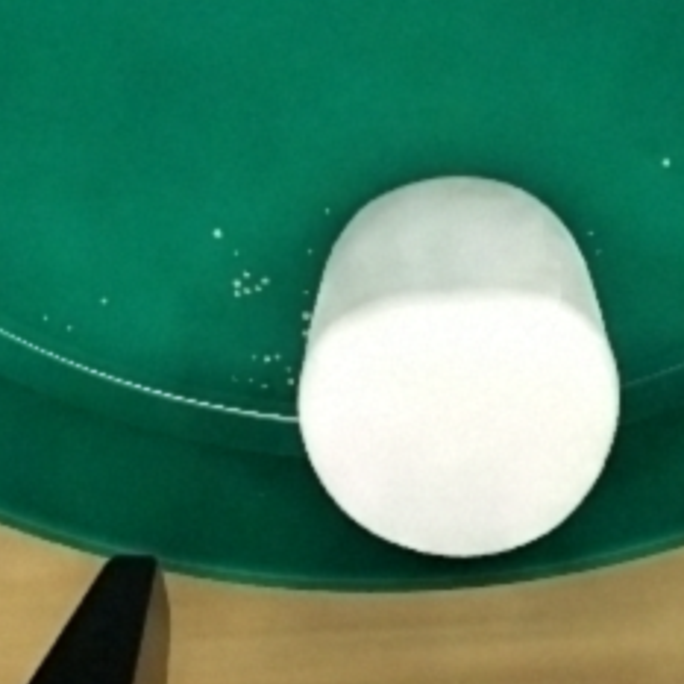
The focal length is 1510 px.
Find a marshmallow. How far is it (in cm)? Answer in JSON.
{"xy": [435, 289], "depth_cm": 13.3}
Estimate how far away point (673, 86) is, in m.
0.153
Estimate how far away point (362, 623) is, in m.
0.181
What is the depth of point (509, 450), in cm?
13.6
